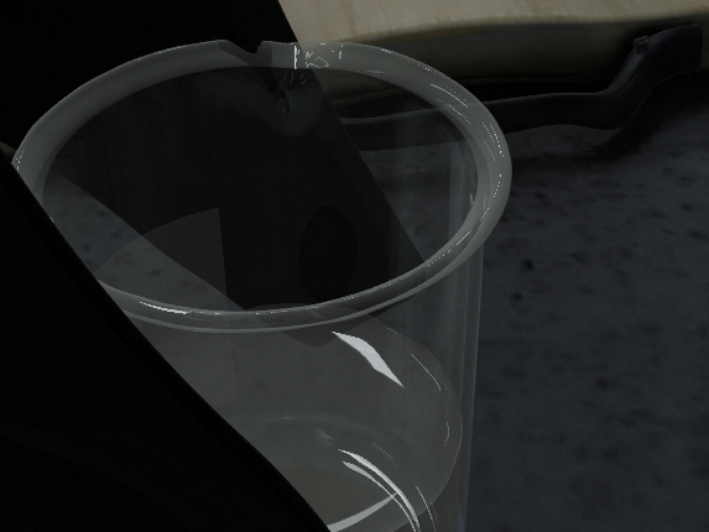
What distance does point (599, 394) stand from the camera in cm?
22.8

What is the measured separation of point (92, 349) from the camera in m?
0.107

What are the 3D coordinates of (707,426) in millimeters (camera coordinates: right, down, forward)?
(59, 27, 222)

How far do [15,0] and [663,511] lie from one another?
4.90 inches

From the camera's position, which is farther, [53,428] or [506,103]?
[506,103]

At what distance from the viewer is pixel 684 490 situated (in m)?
0.211

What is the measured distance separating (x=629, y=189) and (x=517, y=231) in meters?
0.028

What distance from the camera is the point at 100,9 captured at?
0.490 feet

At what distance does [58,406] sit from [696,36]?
0.223 metres

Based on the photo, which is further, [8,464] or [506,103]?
[506,103]

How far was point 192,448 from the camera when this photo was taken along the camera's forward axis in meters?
0.113

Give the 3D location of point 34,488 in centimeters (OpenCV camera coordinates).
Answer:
(-2.9, 2.0, 11.8)

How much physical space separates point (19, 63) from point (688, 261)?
146 mm

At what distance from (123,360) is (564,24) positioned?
204 mm

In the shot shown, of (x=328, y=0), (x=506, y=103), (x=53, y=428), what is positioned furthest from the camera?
(x=328, y=0)

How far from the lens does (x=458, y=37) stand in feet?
0.964

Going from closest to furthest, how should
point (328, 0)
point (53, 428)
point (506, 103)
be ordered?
1. point (53, 428)
2. point (506, 103)
3. point (328, 0)

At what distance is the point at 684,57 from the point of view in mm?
294

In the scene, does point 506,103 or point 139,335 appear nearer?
point 139,335

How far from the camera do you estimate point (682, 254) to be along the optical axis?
0.258m

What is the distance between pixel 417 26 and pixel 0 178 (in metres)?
0.200

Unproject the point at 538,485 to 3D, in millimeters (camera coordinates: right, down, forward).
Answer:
(30, 35, 212)

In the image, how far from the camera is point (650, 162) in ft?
0.928
